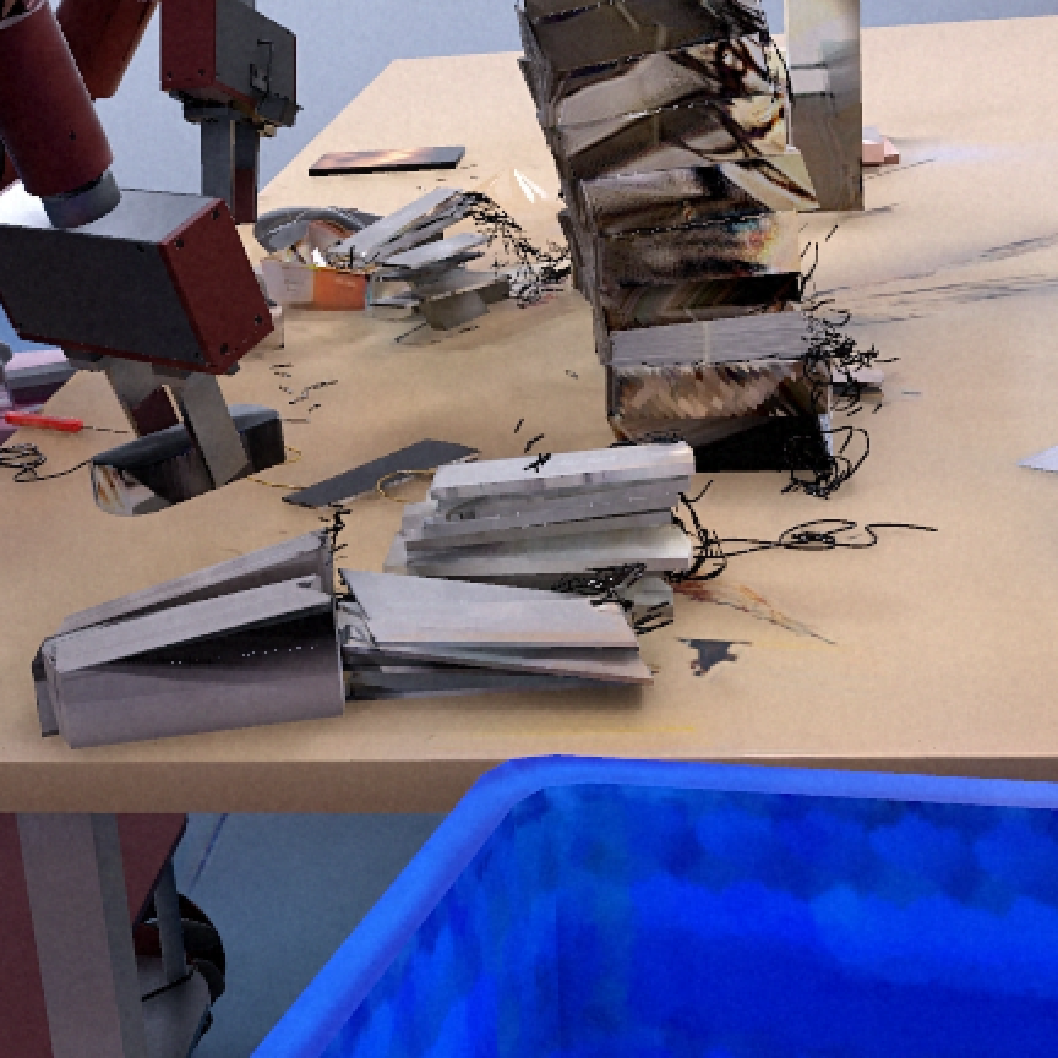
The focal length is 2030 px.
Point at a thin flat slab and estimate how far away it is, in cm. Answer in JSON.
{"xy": [625, 672], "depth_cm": 90.4}
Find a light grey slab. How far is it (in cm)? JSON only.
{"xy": [584, 461], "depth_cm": 102.6}
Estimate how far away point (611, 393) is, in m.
1.205
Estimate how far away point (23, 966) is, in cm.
151.3
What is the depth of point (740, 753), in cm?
85.8
